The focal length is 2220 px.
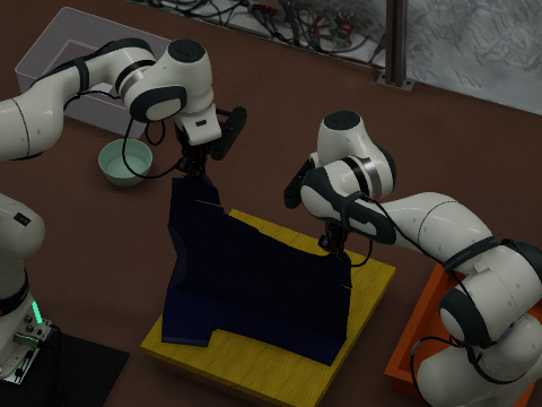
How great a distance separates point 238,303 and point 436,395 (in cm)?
65.8

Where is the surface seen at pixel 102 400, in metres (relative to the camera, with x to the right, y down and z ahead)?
(-0.347, 0.405, 4.560)

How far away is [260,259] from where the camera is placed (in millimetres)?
4511

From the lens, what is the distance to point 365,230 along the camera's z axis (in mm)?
3971

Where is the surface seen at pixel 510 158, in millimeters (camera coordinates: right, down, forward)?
(540, -100, 4986)

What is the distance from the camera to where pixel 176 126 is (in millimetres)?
4290

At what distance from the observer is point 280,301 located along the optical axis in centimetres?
456.3

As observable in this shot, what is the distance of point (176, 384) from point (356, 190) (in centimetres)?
75.1

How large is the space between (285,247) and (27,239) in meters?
0.512

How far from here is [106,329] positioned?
4.691 m

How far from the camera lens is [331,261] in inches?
173.14

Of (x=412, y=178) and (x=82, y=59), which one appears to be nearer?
(x=82, y=59)

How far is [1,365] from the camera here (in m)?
4.591

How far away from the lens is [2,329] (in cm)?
456.6

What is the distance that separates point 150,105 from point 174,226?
48.1 centimetres

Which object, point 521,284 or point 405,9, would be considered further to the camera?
point 405,9

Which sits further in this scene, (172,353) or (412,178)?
(412,178)
